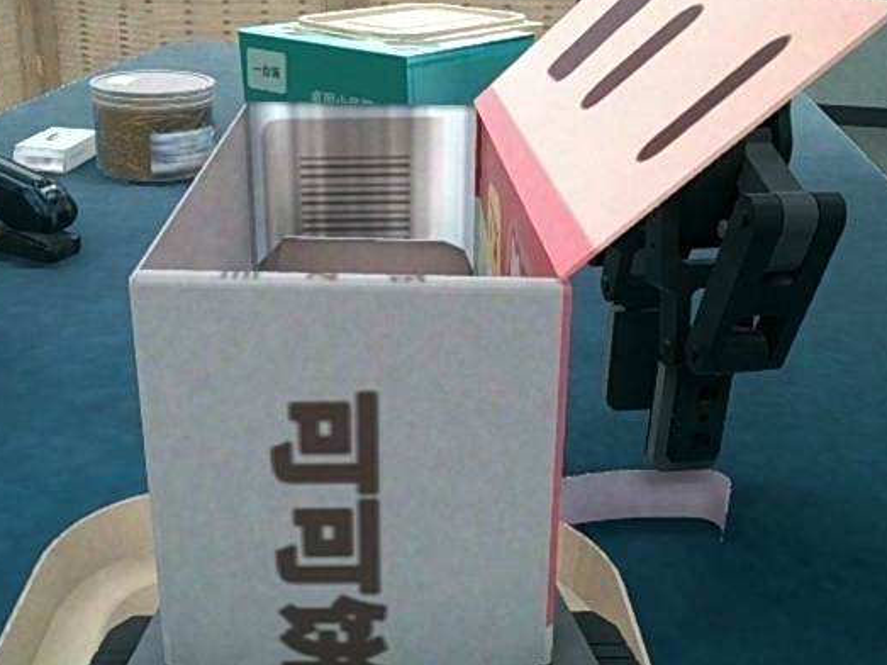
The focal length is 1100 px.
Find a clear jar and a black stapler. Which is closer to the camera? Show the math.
Clear jar: pixel (182, 153), depth ≈ 74.0 cm
Black stapler: pixel (41, 238), depth ≈ 59.3 cm
Depths: 59.3 < 74.0
Answer: black stapler
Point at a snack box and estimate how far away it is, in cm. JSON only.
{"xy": [416, 365], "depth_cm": 10.8}
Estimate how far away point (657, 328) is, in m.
0.374
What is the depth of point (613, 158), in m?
0.118
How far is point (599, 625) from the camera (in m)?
0.141
